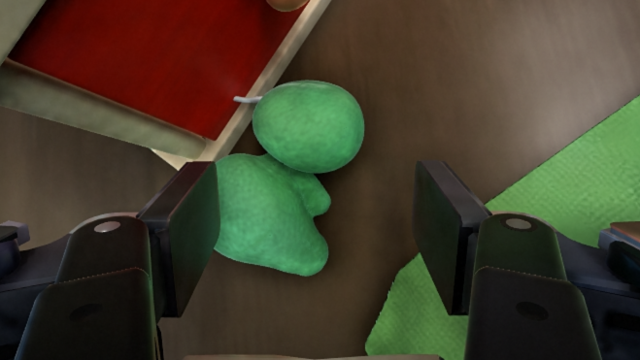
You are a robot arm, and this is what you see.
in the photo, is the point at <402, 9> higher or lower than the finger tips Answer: In the photo, the point at <402, 9> appears higher than the finger tips.
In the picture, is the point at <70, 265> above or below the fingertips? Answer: The point at <70, 265> appears below the fingertips in the picture.
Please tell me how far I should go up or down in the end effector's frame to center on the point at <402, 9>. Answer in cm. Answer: Go 5.1 cm up.
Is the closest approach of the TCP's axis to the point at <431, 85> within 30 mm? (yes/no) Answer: no
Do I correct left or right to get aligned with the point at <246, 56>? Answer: Looks like left.
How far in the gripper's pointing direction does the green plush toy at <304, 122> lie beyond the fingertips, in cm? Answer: Roughly 1.7 cm.
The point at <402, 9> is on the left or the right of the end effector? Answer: Confirmed: right.
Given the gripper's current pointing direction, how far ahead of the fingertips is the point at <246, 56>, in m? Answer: Something like 0.040 m.
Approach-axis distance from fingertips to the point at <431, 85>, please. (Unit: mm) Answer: Around 45 mm forward.
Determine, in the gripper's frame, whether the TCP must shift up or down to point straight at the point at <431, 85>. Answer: It's up.
